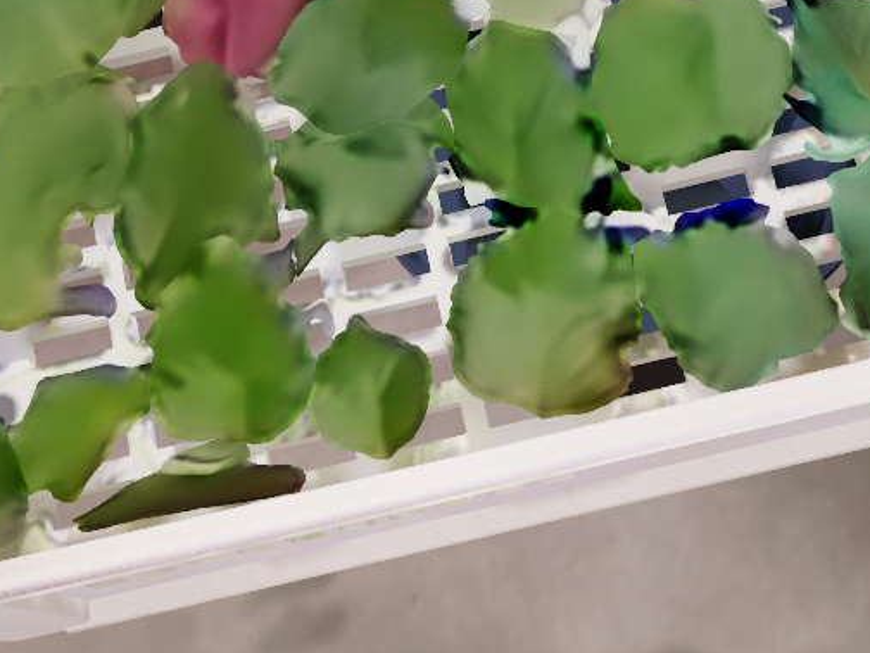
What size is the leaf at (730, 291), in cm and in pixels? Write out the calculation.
Actual span ≈ 6.3 cm
Edges: (661, 333), (805, 247)
Span in pixels = √((805 - 661)² + (333 - 247)²) = 168 px
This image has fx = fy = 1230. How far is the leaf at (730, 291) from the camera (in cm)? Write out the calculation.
Distance from the camera = focal length × actual span / span in pixels = 1230 × 6.3 / 168 = 46.1 cm
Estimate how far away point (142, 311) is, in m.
0.494
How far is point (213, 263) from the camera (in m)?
0.481
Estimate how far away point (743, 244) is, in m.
0.464
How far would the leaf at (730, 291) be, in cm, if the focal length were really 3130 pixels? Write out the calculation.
Distance from the camera = focal length × actual span / span in pixels = 3130 × 6.3 / 168 = 117.4 cm
